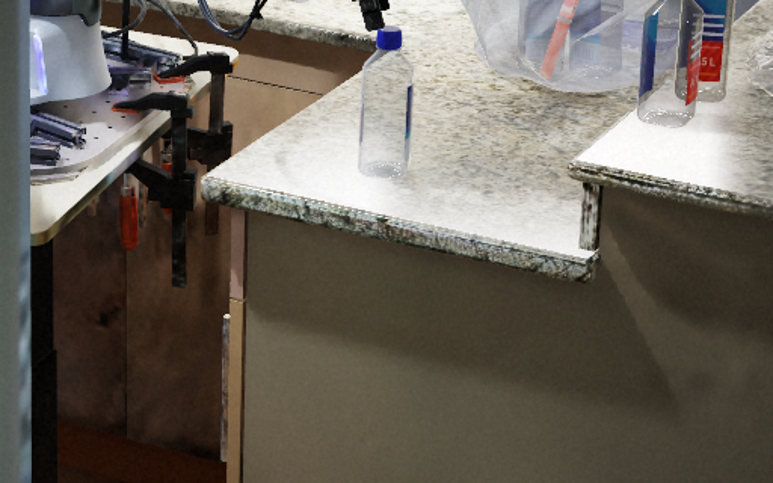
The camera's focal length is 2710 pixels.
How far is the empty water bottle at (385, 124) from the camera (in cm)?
329.8
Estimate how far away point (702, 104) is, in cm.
320.1
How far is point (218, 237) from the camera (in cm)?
398.6
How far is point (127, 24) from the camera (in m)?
3.57
